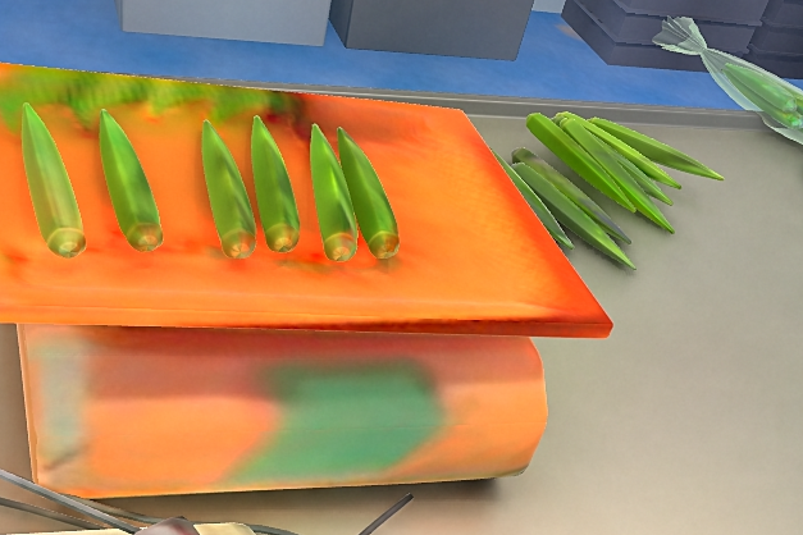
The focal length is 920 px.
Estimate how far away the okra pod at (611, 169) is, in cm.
83.3
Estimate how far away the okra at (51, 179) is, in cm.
44.9
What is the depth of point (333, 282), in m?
0.476
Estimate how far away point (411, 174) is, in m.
0.571
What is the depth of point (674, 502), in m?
0.562
